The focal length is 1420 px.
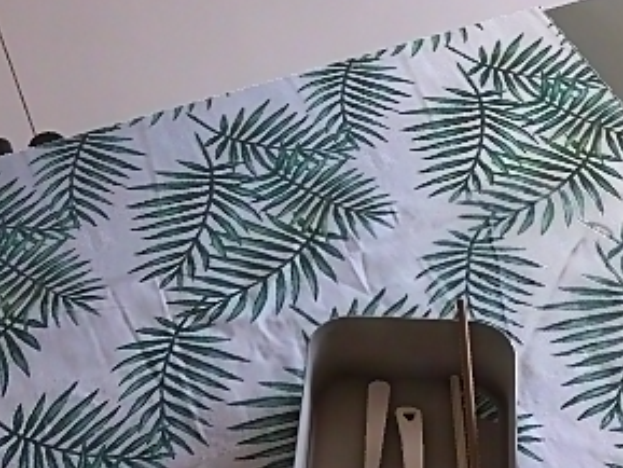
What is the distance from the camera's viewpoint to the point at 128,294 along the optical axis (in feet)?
3.175

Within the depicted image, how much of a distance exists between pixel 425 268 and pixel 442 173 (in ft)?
0.315

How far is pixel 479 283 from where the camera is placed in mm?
963

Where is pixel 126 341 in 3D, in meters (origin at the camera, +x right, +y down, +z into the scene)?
(-0.122, 0.071, 0.938)

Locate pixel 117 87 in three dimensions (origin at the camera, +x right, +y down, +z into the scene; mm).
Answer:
(-266, -201, 1965)

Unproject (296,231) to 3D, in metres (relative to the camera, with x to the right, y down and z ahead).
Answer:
(-0.011, -0.001, 1.004)

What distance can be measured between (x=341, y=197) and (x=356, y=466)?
0.778ft

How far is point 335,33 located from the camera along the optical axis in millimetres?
2032

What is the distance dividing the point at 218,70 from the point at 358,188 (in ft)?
3.227

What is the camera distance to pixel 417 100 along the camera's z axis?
3.610 feet

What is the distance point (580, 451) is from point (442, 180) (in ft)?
0.832

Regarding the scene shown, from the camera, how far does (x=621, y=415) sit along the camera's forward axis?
2.891 feet

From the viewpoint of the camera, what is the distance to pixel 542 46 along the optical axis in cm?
114.1

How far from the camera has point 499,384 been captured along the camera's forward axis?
88.9 cm

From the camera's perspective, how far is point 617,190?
102.1 cm

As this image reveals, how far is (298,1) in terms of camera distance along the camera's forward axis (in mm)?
2089

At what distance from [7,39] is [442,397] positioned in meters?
1.321

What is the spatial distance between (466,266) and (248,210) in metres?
0.163
